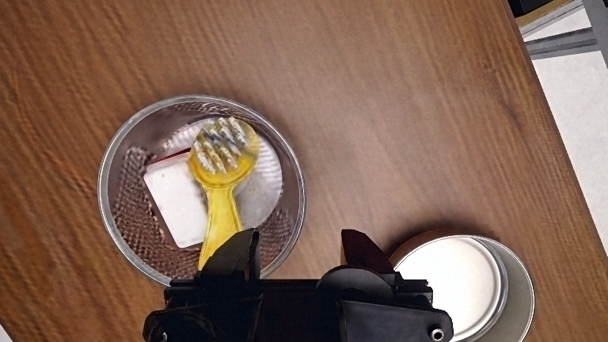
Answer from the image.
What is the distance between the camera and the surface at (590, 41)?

0.404 m

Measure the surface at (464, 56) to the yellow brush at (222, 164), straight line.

0.168 m

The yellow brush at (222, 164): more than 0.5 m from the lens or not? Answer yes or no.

no

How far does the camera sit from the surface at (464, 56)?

0.264 m

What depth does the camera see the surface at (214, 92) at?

0.266 m

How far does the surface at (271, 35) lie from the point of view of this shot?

0.260 m

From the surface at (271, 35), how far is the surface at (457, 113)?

0.131 m

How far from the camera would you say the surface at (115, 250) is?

0.285 m

